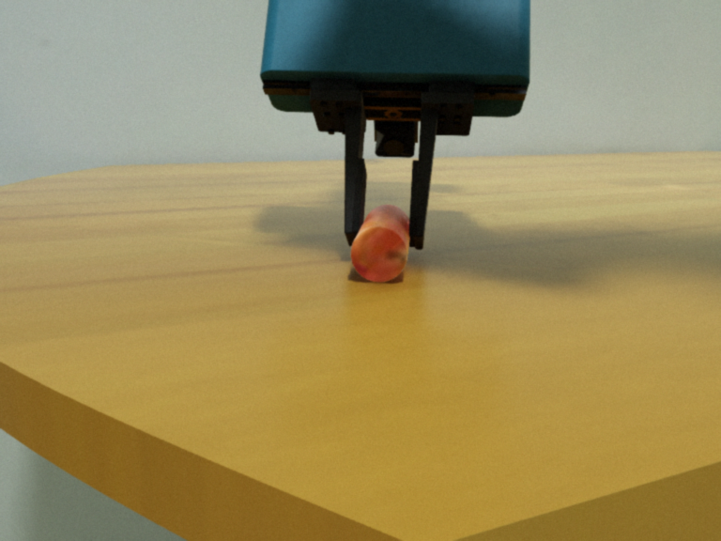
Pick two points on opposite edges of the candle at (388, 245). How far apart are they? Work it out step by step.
True size ≈ 2.5 cm
Edge pixels: (358, 231), (407, 255)
Size in pixels = √((407 − 358)² + (255 − 231)²) = 55 px
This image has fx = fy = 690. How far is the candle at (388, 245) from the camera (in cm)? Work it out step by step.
Depth = focal length × true size / size in pixels = 690 × 2.5 / 55 = 31.4 cm
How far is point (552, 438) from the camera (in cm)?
17.2
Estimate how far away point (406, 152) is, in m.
0.41
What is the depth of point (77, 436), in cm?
19.2
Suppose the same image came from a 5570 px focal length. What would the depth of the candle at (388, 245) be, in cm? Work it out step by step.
Depth = focal length × true size / size in pixels = 5570 × 2.5 / 55 = 253.2 cm
